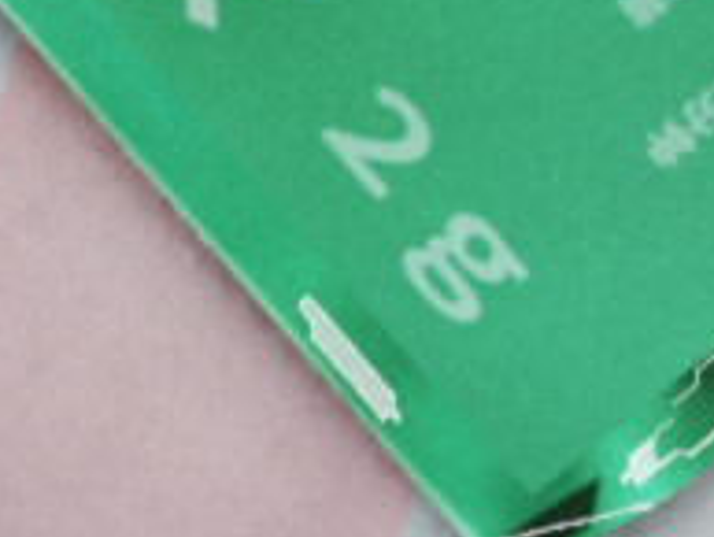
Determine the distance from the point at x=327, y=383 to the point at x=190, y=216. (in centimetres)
1.6 centimetres.

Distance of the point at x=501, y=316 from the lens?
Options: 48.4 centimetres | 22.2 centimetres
48.4 centimetres

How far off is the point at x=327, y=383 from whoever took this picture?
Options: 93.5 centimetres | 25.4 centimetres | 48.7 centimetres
48.7 centimetres

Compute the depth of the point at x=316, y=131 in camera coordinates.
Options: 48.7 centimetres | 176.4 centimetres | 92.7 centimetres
48.7 centimetres

